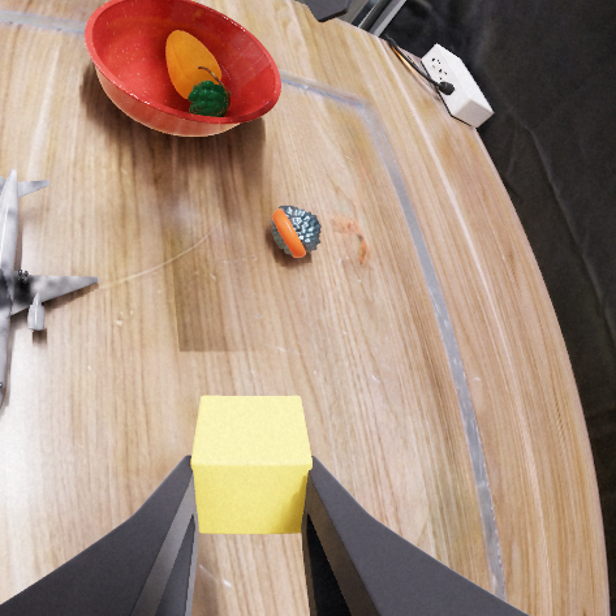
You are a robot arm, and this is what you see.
Question: Estimate the camera's range to the orange toy vegetable located at (184, 48). [inches]
Answer: About 12.0 inches.

Question: Can you tell how far the white power outlet box located at (453, 72) is from the camera, in inches?
Answer: About 24.2 inches.

Question: Could you figure out which of the surface at (48, 518) and the yellow block located at (255, 474) is farther away?
Answer: The surface at (48, 518).

Question: Estimate depth: the surface at (224, 489). [inches]
Answer: About 3.7 inches.

Question: Can you tell if the surface at (305, 518) is more than 8.7 inches away from the camera?
Answer: Nope.

Question: Tell me how far it is between the white power outlet box located at (453, 72) and the surface at (507, 258). [inches]
Answer: About 12.5 inches.

Question: Now determine: the surface at (578, 113) or the surface at (287, 541), which is farther from the camera?
Answer: The surface at (578, 113).

Question: Could you tell me how far apart the orange toy vegetable located at (184, 48) and the yellow block located at (255, 474) really are, in inches?
Answer: About 13.3 inches.

